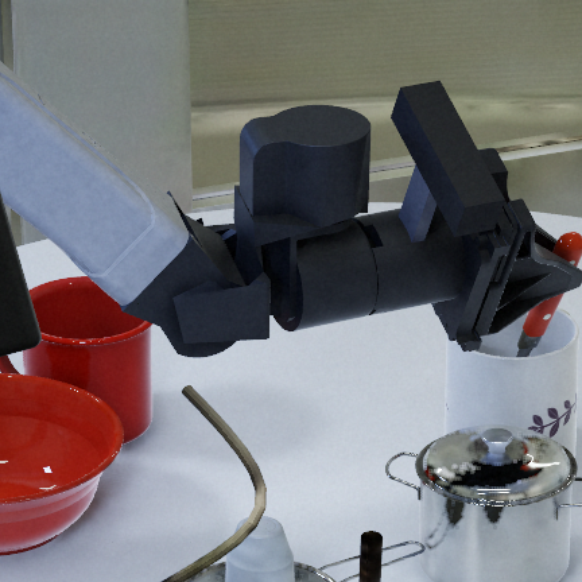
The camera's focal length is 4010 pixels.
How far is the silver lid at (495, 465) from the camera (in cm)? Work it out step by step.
Real size: about 9.6 cm
Edge pixels: (414, 465), (577, 465)
Size in the image = 577 - 414 = 163 px
Depth = focal length * real size / size in the image = 4010 * 9.6 / 163 = 236.2 cm
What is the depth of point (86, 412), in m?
2.46
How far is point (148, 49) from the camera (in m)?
3.66
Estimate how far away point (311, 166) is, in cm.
221.4
